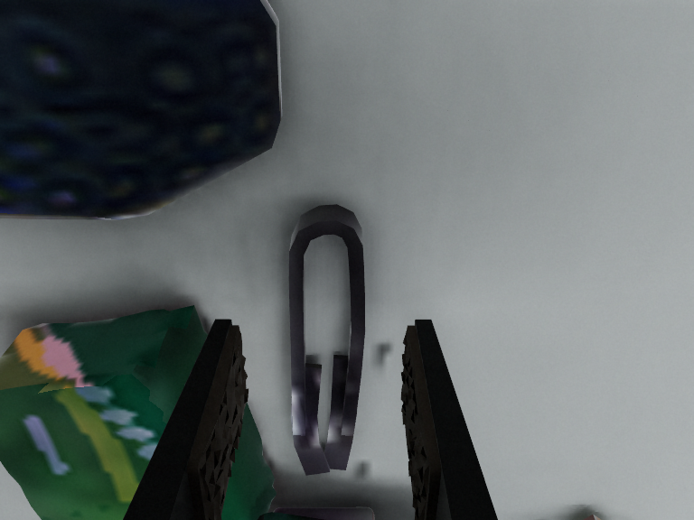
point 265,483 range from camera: 207 mm
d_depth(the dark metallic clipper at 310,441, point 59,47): 100 mm
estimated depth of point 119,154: 113 mm
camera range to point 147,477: 100 mm
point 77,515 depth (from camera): 179 mm
